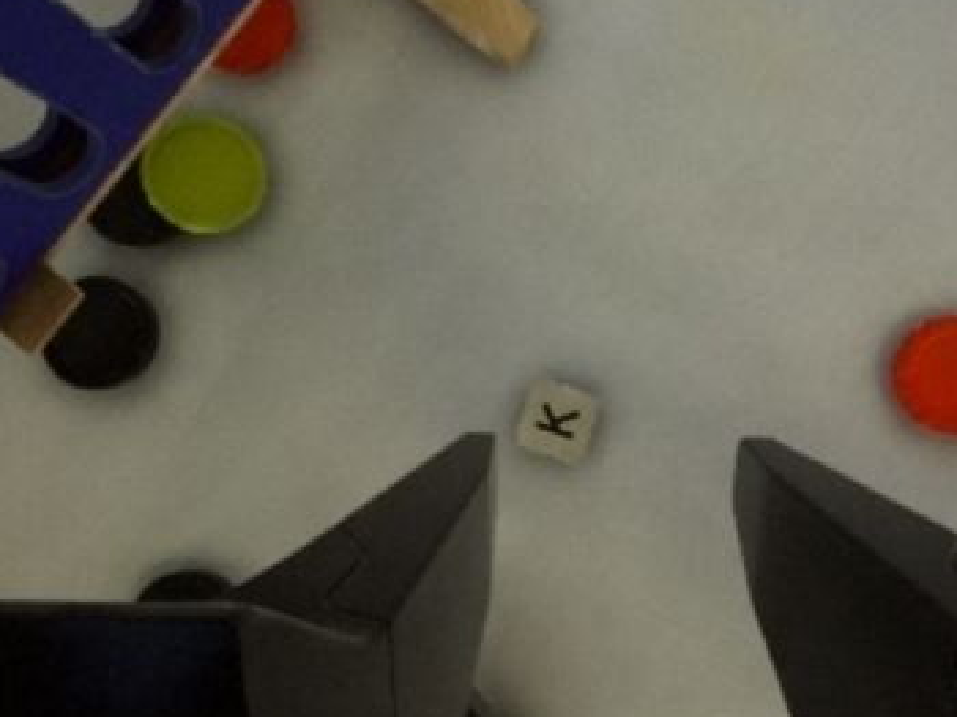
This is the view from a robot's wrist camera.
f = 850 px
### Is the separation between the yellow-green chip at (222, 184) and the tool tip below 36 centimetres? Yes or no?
Yes.

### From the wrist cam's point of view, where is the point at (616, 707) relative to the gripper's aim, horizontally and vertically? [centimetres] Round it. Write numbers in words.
Right one centimetre, down twelve centimetres.

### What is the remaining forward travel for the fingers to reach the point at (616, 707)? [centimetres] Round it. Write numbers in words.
Eight centimetres.

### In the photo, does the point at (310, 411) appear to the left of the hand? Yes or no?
Yes.

